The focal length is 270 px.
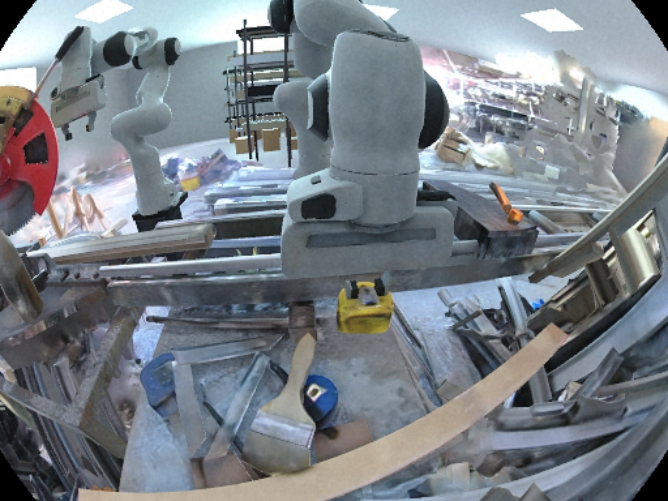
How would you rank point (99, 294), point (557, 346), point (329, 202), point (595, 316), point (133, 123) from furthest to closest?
point (133, 123) → point (595, 316) → point (99, 294) → point (557, 346) → point (329, 202)

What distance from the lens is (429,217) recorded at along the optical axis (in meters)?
0.270

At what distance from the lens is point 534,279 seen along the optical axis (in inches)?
17.09

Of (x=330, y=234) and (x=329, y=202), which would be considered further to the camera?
(x=330, y=234)

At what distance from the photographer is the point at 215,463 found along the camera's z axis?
214 millimetres

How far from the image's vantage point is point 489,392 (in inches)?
10.60

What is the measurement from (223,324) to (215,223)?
26.5 centimetres

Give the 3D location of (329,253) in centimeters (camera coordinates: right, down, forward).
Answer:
(-0.5, 0.3, 27.8)

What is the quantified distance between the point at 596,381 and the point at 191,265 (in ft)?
2.353

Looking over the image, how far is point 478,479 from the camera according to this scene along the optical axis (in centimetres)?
18.5

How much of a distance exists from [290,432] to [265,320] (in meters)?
0.196

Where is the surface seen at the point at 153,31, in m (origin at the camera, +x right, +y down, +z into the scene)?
(-0.632, -0.764, 0.558)

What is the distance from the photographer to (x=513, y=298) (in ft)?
2.582

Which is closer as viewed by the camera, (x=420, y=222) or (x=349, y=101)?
(x=349, y=101)

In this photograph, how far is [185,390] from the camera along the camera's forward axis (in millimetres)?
268

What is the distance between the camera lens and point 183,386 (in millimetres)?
271

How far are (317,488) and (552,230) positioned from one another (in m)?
0.783

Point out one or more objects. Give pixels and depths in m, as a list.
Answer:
- yellow tape measure [356, 321]: 0.302 m
- paint brush [274, 420]: 0.243 m
- long grey metal bar [154, 288]: 0.368 m
- long dark rectangular block [484, 215]: 0.429 m
- long wooden strip [435, 435]: 0.231 m
